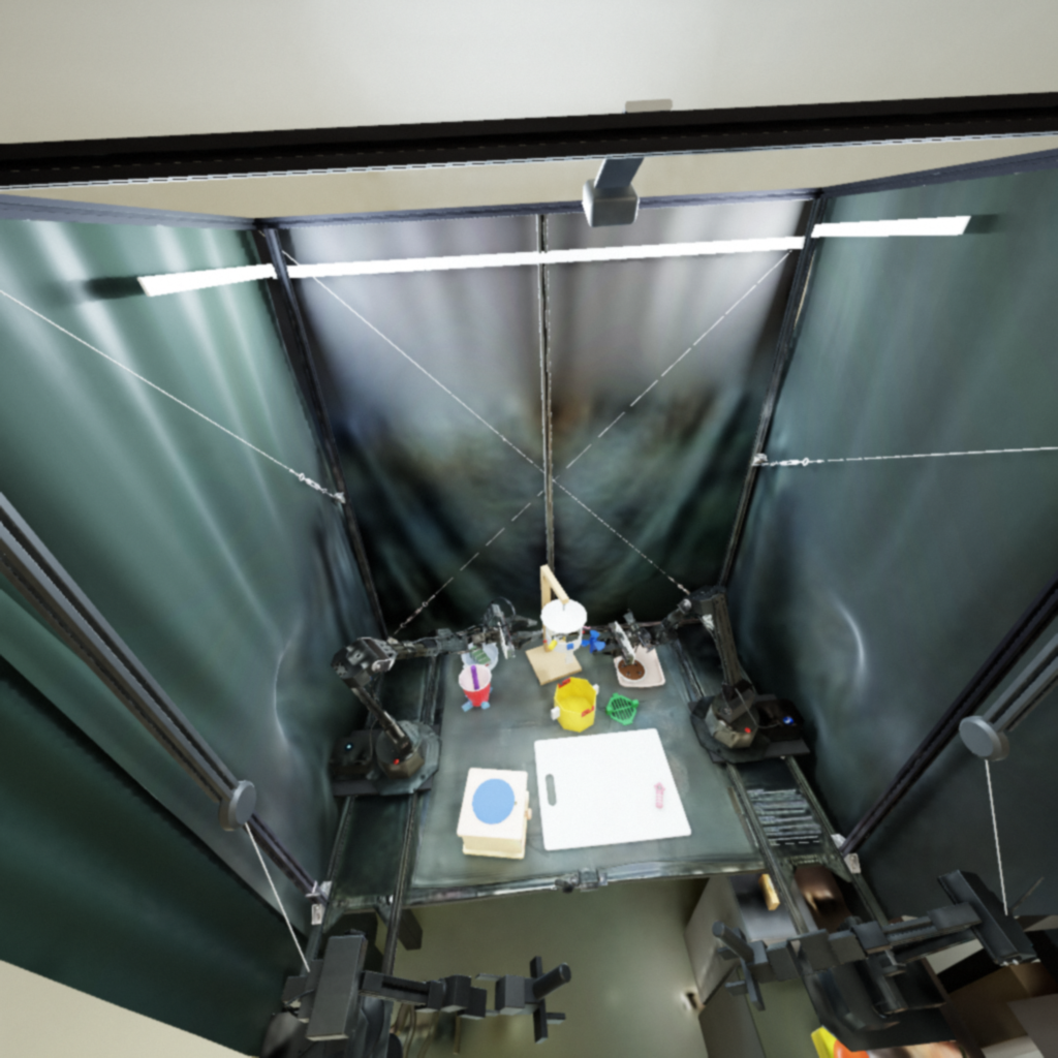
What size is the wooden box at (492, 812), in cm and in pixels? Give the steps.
Actual size ~ 17.1 cm
Opposite edges: (460, 809), (530, 816)
Size in pixels = sqrt((530 - 460)**2 + (816 - 809)**2) = 70 px
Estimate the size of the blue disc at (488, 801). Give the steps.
Actual size ~ 10.1 cm
Opposite edges: (472, 801), (514, 801)
Size in pixels = 514 - 472 = 42 px
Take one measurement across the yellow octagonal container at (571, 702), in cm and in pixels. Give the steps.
Actual size ~ 12.1 cm
Opposite edges: (553, 699), (594, 708)
Size in pixels = sqrt((594 - 553)**2 + (708 - 699)**2) = 42 px
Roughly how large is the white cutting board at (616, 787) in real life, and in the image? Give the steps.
Actual size ~ 36.1 cm
Opposite edges: (539, 796), (674, 782)
Size in pixels = sqrt((674 - 539)**2 + (796 - 782)**2) = 136 px
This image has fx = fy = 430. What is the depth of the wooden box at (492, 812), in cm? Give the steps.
Depth = focal length * actual size / size in pixels = 430 * 17.1 / 70 = 105.0 cm
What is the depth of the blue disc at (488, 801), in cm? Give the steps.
Depth = focal length * actual size / size in pixels = 430 * 10.1 / 42 = 103.4 cm
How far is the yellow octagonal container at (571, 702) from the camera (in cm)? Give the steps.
Depth = focal length * actual size / size in pixels = 430 * 12.1 / 42 = 123.9 cm
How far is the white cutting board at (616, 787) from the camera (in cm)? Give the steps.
Depth = focal length * actual size / size in pixels = 430 * 36.1 / 136 = 114.1 cm
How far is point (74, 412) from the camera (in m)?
0.514
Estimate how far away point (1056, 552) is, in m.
0.588
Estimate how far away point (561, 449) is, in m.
1.227
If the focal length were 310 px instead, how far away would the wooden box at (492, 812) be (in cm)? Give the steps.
Depth = focal length * actual size / size in pixels = 310 * 17.1 / 70 = 75.7 cm
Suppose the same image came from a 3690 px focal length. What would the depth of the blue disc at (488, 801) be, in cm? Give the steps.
Depth = focal length * actual size / size in pixels = 3690 * 10.1 / 42 = 887.4 cm
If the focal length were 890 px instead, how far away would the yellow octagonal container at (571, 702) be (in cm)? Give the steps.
Depth = focal length * actual size / size in pixels = 890 * 12.1 / 42 = 256.4 cm
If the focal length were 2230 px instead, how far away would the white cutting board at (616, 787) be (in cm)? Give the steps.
Depth = focal length * actual size / size in pixels = 2230 * 36.1 / 136 = 591.9 cm
